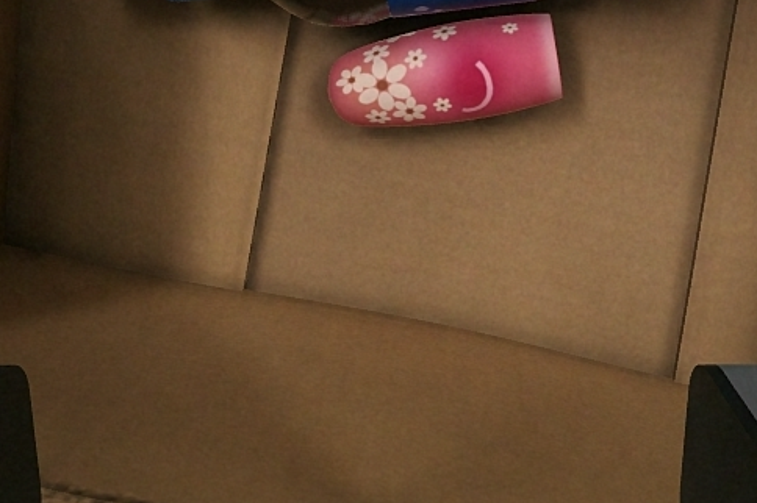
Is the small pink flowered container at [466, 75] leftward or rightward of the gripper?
right
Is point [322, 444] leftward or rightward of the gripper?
left
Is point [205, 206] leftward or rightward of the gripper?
left
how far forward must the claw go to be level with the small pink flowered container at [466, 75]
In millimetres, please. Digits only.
200
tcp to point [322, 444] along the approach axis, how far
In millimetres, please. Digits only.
106
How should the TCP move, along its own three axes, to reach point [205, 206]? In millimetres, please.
left 68, down 51 and forward 230
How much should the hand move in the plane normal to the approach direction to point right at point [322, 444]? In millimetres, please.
left 15 and down 69
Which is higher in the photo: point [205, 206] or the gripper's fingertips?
point [205, 206]
